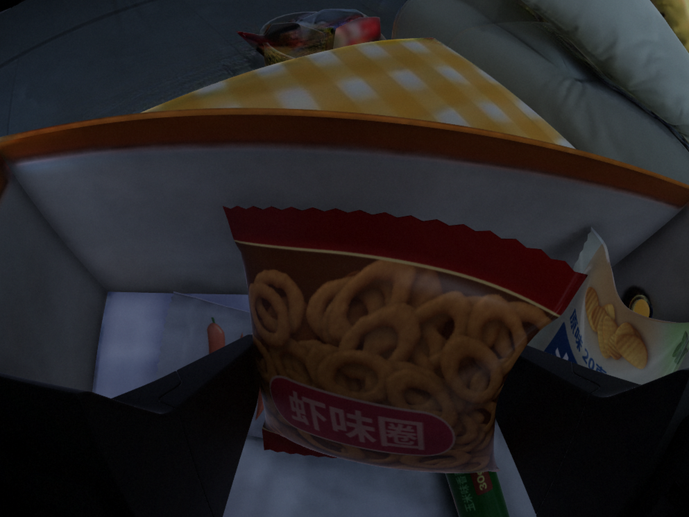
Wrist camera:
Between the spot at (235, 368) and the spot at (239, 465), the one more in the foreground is the spot at (235, 368).
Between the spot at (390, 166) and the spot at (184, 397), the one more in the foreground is the spot at (184, 397).
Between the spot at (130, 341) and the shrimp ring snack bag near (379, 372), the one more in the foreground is the shrimp ring snack bag near (379, 372).
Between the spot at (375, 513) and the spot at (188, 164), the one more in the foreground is the spot at (188, 164).
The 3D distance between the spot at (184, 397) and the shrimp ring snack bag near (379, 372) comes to 39 mm.
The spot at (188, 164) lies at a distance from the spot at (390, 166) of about 59 mm.
